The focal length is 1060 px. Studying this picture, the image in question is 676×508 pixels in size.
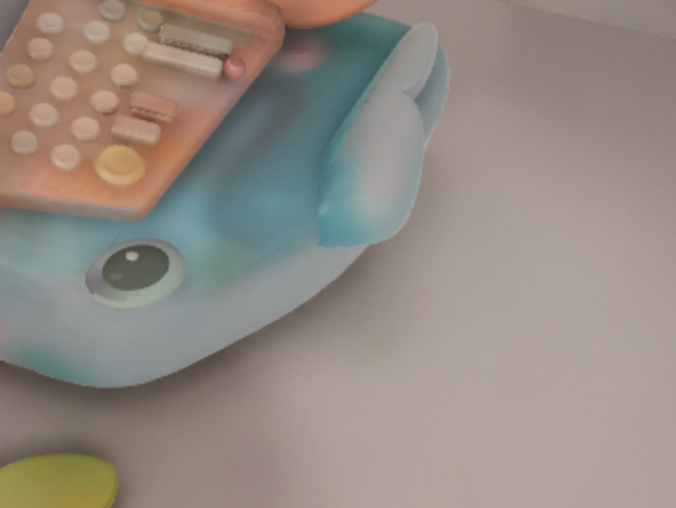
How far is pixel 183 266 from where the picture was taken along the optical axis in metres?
0.327

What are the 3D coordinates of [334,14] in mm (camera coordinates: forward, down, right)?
(388, -86, -2)

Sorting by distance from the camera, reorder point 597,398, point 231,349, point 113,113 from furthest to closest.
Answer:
1. point 597,398
2. point 231,349
3. point 113,113

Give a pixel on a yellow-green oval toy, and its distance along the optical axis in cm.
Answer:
(33, 507), 33.1 cm

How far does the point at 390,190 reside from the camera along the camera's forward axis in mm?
364

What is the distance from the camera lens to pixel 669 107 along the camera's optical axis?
0.539 metres

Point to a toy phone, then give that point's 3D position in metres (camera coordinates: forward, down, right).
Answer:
(51, 146), at (0.333, -0.034, -0.091)

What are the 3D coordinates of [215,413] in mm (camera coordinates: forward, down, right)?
(379, 57, -44)

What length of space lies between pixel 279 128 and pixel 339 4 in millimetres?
53

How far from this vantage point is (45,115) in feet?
1.106

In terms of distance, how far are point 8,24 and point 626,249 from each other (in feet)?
0.900

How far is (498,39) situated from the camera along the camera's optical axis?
1.769 ft

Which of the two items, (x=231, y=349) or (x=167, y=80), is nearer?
(x=167, y=80)

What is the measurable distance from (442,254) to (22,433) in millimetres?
187

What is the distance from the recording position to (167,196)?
1.125 feet

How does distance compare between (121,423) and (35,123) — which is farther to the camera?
(121,423)

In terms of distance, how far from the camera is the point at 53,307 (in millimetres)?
325

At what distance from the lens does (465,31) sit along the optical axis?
537 millimetres

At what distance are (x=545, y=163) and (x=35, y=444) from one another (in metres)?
0.264
